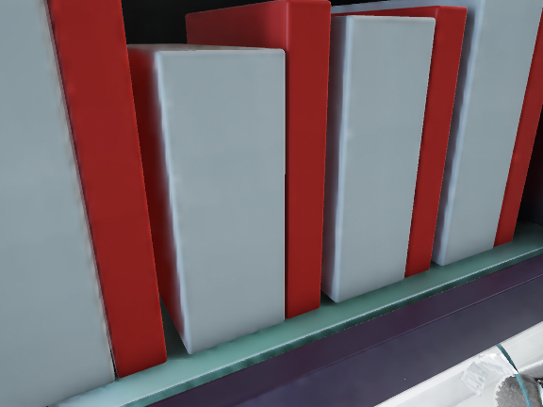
The red box seen at (239, 28) and the point at (432, 0) differ in depth, and the closer of them is the red box seen at (239, 28).
Along the camera's viewing axis, the point at (285, 195) is 21.0 centimeters out.
The depth of the point at (56, 219) is 16.1 centimeters.
